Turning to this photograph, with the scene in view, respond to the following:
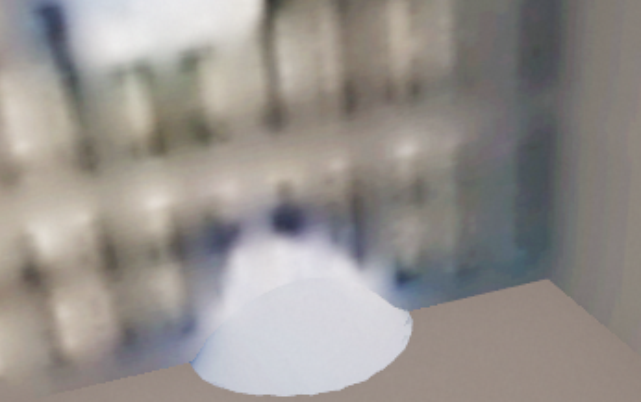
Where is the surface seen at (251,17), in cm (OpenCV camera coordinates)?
(-2.6, -6.9, 30.6)

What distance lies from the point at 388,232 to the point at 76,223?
13.4cm

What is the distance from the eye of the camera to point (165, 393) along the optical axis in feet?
1.105

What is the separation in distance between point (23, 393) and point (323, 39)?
19.4 centimetres

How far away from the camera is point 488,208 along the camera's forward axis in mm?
373

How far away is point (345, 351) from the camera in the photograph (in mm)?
338

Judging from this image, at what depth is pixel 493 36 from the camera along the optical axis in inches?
13.43

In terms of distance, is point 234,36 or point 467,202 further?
point 467,202

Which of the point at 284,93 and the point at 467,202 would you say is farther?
the point at 467,202

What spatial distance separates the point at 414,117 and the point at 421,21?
0.129 ft

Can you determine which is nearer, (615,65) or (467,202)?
(615,65)

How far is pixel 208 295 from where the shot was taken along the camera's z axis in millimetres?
346

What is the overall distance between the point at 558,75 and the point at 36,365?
25.1 cm

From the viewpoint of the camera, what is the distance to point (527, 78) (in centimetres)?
35.4

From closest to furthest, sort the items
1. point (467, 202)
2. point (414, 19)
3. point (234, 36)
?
point (234, 36), point (414, 19), point (467, 202)

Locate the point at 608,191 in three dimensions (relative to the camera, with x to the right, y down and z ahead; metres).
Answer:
(0.113, -0.004, 0.340)

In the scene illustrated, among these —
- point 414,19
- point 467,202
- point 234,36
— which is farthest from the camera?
point 467,202

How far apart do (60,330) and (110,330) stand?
21mm

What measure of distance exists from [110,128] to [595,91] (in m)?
0.189

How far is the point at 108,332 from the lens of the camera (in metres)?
0.338

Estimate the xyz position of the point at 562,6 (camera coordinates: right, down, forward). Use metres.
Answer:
(0.096, -0.078, 0.343)

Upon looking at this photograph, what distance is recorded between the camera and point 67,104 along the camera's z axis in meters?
0.296

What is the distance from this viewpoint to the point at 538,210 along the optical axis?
38.2 centimetres
